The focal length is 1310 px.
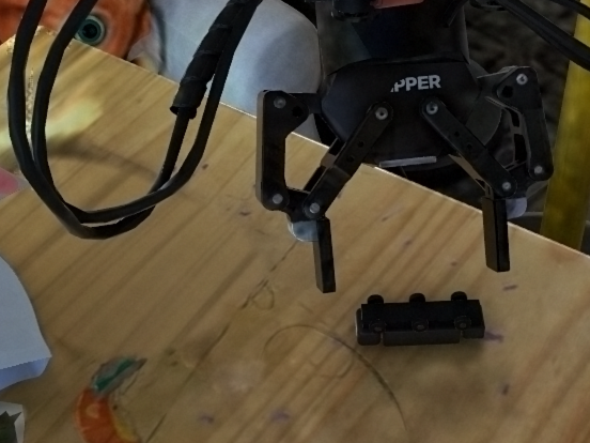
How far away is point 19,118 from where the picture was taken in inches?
16.29

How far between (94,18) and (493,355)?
3.112 feet

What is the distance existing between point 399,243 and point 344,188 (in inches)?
2.24

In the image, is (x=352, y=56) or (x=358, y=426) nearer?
(x=352, y=56)

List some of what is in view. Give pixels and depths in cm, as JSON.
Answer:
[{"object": "black toy vehicle", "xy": [446, 327], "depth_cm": 70.6}]

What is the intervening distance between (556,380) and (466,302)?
6.4 cm

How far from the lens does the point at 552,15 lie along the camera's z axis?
249.3cm

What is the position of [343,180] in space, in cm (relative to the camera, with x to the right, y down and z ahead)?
(2.4, -2.0, 64.9)

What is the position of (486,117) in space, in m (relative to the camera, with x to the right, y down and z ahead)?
(0.331, -0.180, 2.244)

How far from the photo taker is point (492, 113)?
2.25m

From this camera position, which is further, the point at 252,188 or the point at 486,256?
the point at 252,188

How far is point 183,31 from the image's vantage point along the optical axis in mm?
1566

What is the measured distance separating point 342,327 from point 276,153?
0.13 m

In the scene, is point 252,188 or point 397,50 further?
point 252,188

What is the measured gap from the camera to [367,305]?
2.338 ft

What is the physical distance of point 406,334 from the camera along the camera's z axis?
27.82 inches

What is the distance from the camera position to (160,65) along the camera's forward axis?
5.477 ft

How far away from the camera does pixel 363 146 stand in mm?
646
